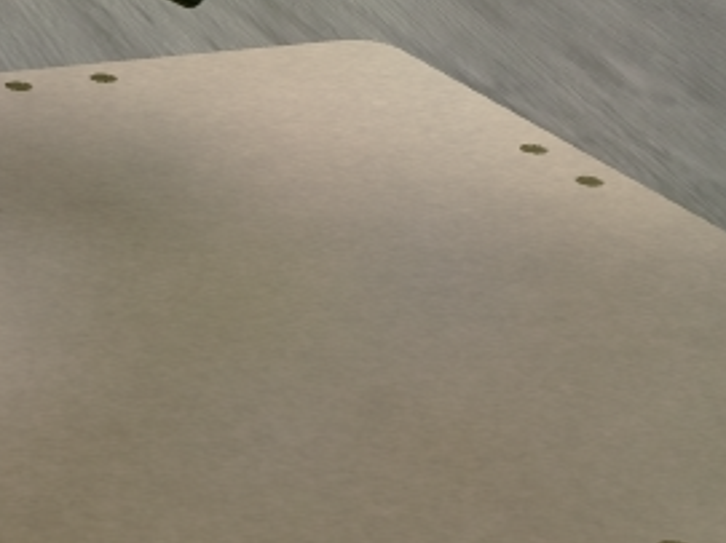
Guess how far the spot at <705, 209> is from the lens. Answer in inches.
15.1
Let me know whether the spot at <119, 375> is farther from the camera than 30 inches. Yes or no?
no
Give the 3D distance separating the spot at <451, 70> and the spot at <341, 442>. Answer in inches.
5.2
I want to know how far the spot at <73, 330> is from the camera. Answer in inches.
12.6
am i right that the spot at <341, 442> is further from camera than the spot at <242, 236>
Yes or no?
no
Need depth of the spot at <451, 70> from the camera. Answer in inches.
16.8
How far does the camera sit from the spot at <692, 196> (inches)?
15.3
